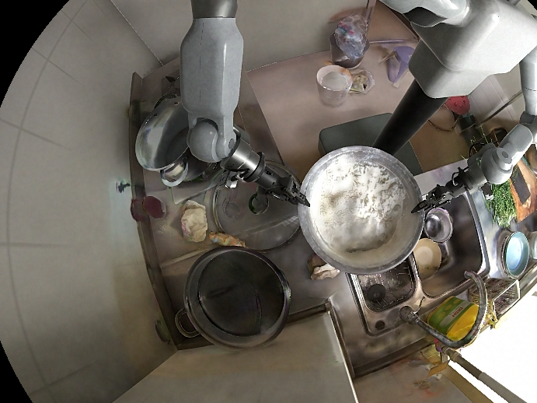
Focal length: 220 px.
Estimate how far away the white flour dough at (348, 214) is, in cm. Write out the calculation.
Actual size ~ 30.5 cm
Endpoints: (329, 248), (379, 164)
Size in pixels = sqrt((379 - 329)**2 + (248 - 164)**2) = 98 px
Depth = focal length * actual size / size in pixels = 220 * 30.5 / 98 = 68.5 cm
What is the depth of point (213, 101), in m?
0.310
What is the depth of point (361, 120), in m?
1.255
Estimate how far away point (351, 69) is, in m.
1.574
